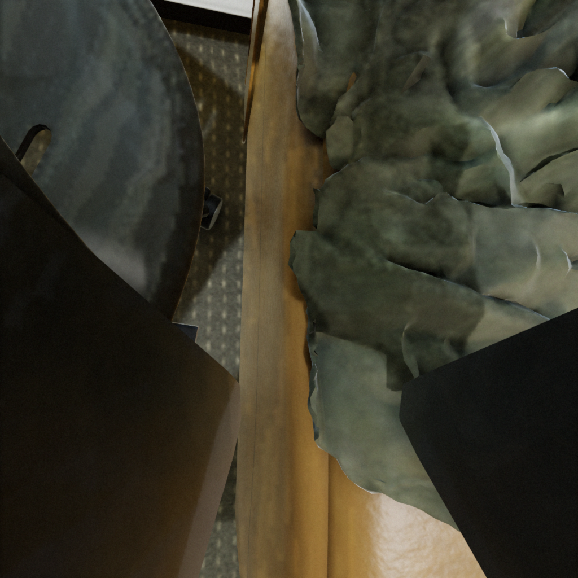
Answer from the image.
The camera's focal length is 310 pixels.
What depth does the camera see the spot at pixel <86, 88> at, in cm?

8.6 cm

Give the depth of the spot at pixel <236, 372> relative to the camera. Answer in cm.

54.5 cm

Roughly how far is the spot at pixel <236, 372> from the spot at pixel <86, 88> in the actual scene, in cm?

50.3 cm

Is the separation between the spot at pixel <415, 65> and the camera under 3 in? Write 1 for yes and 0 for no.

0

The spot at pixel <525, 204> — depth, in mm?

102 mm

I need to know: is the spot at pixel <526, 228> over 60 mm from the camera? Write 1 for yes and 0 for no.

1

